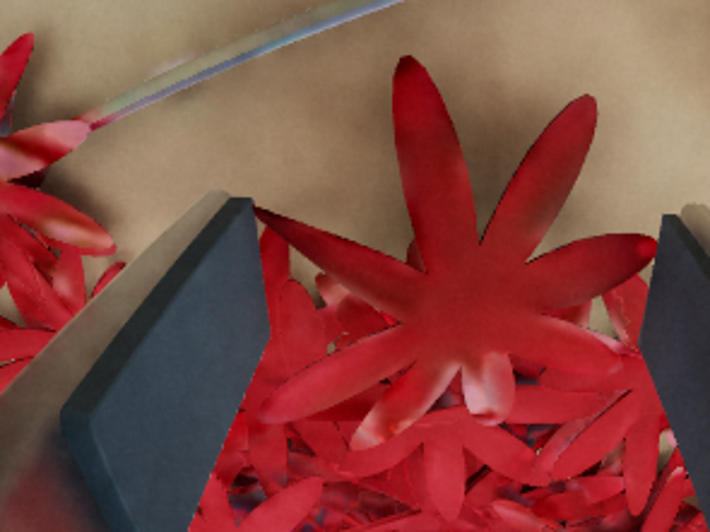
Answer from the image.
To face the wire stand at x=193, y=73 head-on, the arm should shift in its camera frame up.
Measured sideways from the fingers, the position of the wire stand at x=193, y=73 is 4.3 centimetres to the left.
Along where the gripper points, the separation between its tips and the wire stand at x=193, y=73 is 2.5 centimetres.
